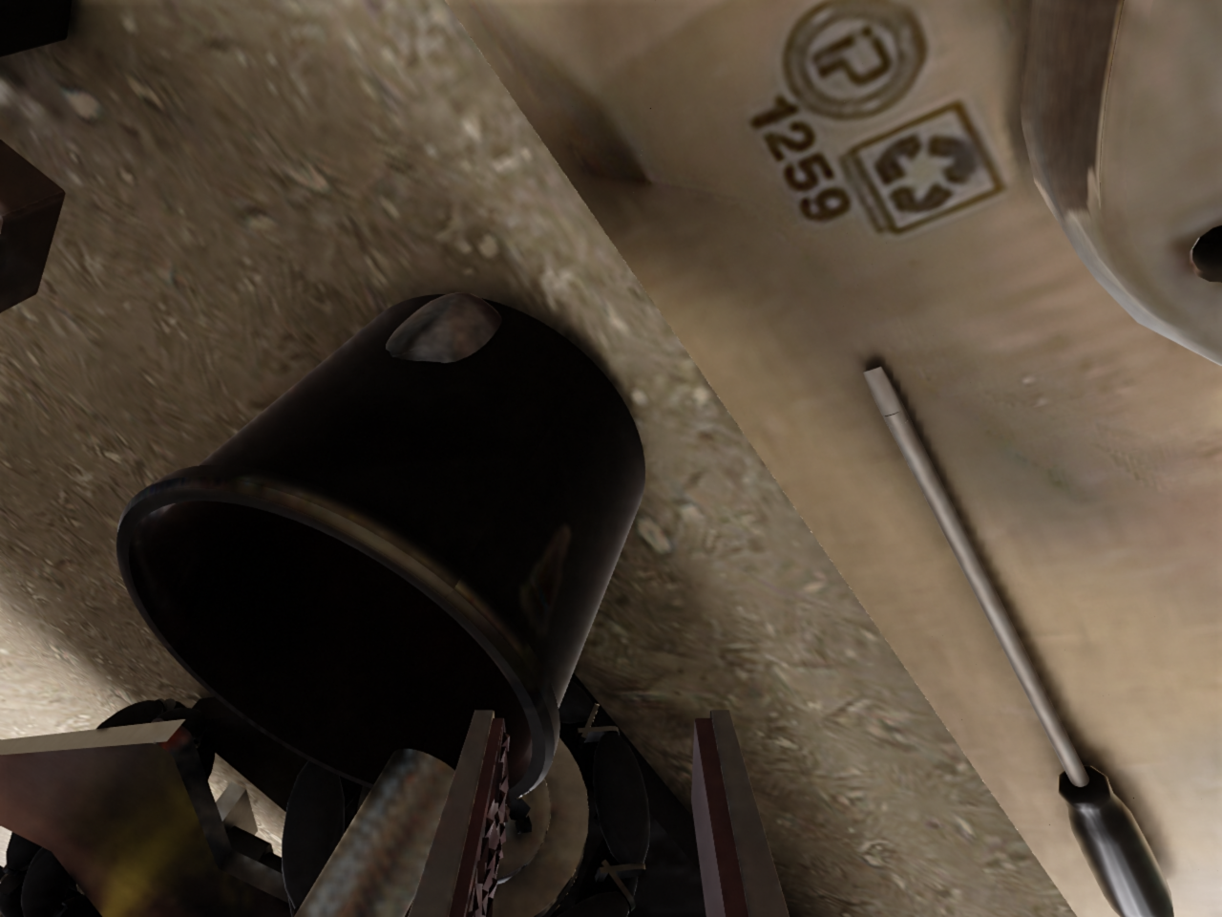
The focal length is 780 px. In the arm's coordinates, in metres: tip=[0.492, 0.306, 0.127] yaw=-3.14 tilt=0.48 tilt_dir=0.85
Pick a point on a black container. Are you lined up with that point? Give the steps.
Black container: at (442, 550)
Where the gripper would land: (743, 383)
Offset right in the picture ≈ -0.051 m
Offset up in the picture ≈ 0.004 m
Picture right, in the arm's axes = (cos(yaw), sin(yaw)) = (cos(-3.14), sin(-3.14)) = (-1.000, -0.002)
Picture up, in the arm's axes = (-sin(yaw), cos(yaw)) = (0.002, -1.000)
Move = offset right × picture right + offset up × picture up = -0.051 × (-1.000, -0.002) + 0.004 × (0.002, -1.000) = (0.051, -0.004) m
Goal = tip + move = (0.492, 0.306) + (0.051, -0.004) = (0.543, 0.302) m
Length of the move = √(0.051² + (-0.004)²) = 0.051 m
Lined up (within 0.02 m)? 0.051 ≥ 0.02, so no
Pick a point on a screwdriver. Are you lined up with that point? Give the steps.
Screwdriver: at (1144, 895)
Where the gripper would land: (743, 383)
Offset right in the picture ≈ 0.178 m
Offset up in the picture ≈ -0.179 m
Picture right, in the arm's axes = (cos(yaw), sin(yaw)) = (cos(-3.14), sin(-3.14)) = (-1.000, -0.002)
Picture up, in the arm's axes = (-sin(yaw), cos(yaw)) = (0.002, -1.000)
Move = offset right × picture right + offset up × picture up = 0.178 × (-1.000, -0.002) + (-0.179) × (0.002, -1.000) = (-0.178, 0.179) m
Goal = tip + move = (0.492, 0.306) + (-0.178, 0.179) = (0.314, 0.485) m
Length of the move = √((-0.178)² + 0.179²) = 0.252 m
Lined up (within 0.02 m)? 0.252 ≥ 0.02, so no
